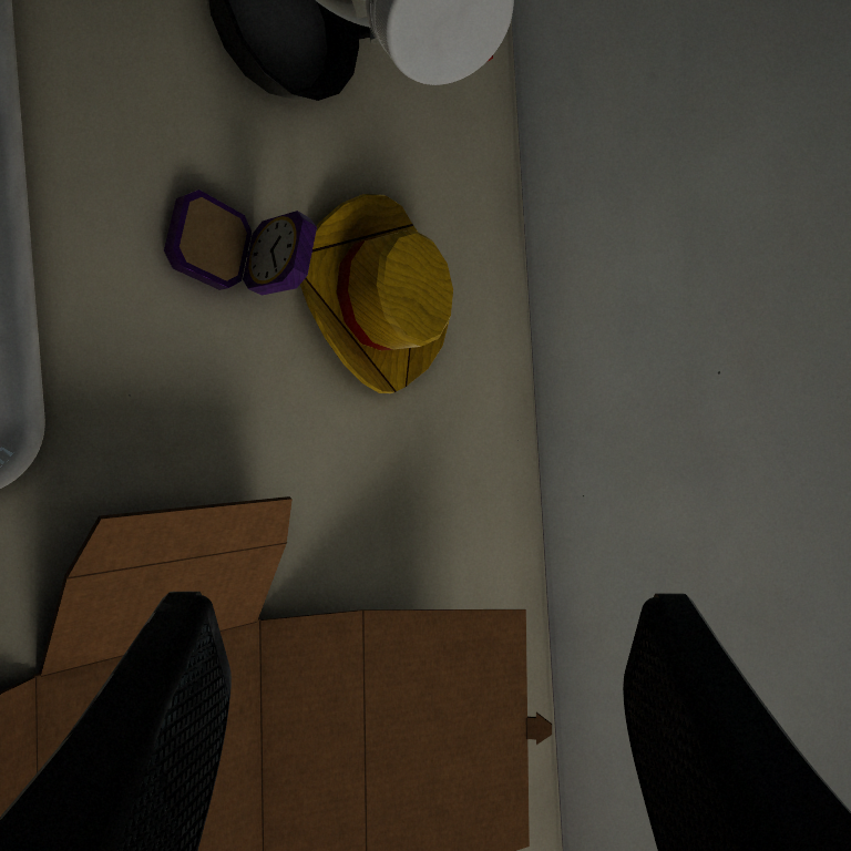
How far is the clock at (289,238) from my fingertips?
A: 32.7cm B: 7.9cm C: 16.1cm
A

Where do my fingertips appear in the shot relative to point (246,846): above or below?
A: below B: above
B

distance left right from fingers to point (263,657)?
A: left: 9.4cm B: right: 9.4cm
A

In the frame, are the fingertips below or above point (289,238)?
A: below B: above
A

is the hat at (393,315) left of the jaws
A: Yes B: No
A

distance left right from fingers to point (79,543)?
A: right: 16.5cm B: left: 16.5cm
B

